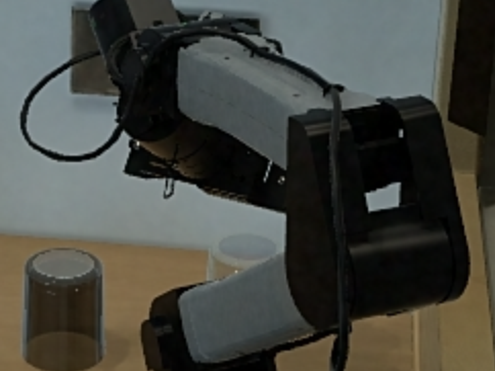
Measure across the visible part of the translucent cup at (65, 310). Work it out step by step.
Physical span ≈ 6.9 cm
Endpoints: (23, 310), (104, 310)
Apparent span = 104 − 23 = 81 px
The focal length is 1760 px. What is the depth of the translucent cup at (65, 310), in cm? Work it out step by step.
Depth = focal length × physical span ÷ apparent span = 1760 × 6.9 ÷ 81 = 149.9 cm
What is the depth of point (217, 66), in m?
1.167
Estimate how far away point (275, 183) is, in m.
1.371
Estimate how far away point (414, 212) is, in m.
1.050
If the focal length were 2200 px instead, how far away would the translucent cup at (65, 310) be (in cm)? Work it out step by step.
Depth = focal length × physical span ÷ apparent span = 2200 × 6.9 ÷ 81 = 187.4 cm
